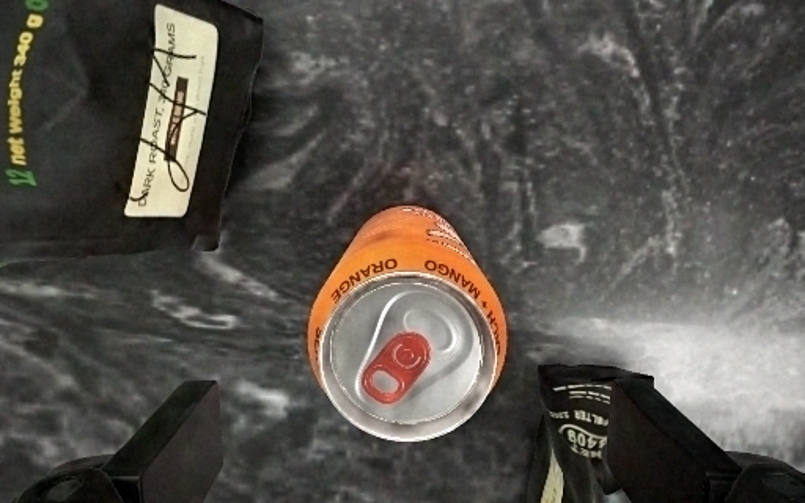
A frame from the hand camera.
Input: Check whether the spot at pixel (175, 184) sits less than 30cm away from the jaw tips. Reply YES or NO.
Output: YES
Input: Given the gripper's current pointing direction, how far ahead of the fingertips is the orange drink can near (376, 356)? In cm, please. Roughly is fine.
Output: About 3cm along the axis.
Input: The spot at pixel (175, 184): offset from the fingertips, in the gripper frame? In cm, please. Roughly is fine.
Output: It's 11cm left, 4cm up and 12cm forward.
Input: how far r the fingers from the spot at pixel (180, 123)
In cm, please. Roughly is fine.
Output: About 17cm straight-line.
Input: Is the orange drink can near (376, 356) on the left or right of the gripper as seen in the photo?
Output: Easy: left.
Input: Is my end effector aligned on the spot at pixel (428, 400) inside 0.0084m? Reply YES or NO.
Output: NO
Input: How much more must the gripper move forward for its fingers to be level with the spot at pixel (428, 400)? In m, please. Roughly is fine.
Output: Close to 0.03m.
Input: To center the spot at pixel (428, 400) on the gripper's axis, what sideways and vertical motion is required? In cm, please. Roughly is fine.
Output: Move 1cm right and 2cm down.
